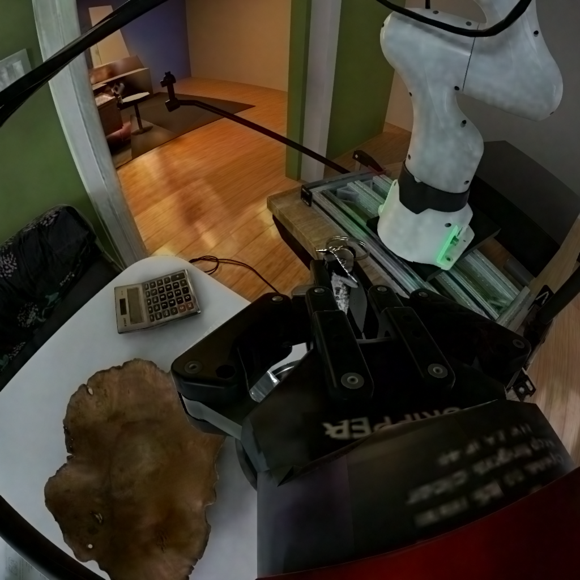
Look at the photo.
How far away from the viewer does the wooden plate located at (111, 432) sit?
Depth: 0.316 m.
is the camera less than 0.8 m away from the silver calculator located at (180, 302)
yep
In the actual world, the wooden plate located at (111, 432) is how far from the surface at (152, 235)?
Approximately 1.589 m.
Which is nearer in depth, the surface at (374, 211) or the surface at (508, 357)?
The surface at (508, 357) is closest.
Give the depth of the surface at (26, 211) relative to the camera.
I'd estimate 0.654 m.
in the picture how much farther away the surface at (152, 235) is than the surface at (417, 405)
It's 1.607 m deeper.
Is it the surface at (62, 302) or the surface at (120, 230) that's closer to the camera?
That would be the surface at (62, 302).
